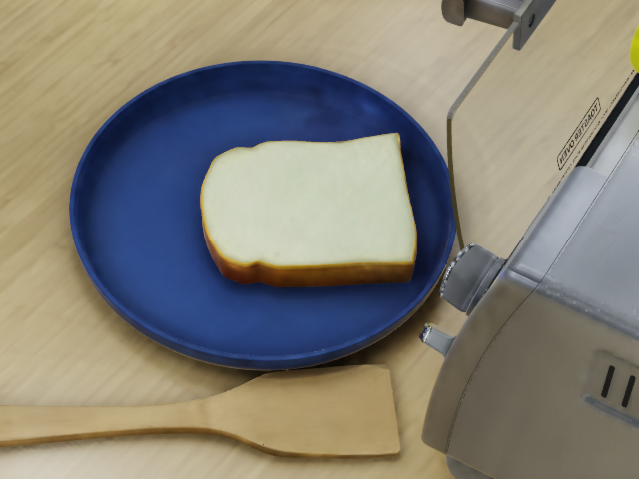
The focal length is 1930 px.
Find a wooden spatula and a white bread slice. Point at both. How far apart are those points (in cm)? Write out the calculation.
Wooden spatula: pixel (298, 417), depth ≈ 113.3 cm
White bread slice: pixel (345, 202), depth ≈ 121.4 cm
Gap across the image ≈ 13.2 cm
Depth gap = 121.4 - 113.3 = 8.1 cm
Straight-line distance = √(gap across the image² + depth gap²) = √(13.2² + 8.1²) = 15.5 cm
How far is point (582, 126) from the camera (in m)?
1.155
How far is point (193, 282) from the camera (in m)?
1.195
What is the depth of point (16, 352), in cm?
116.0
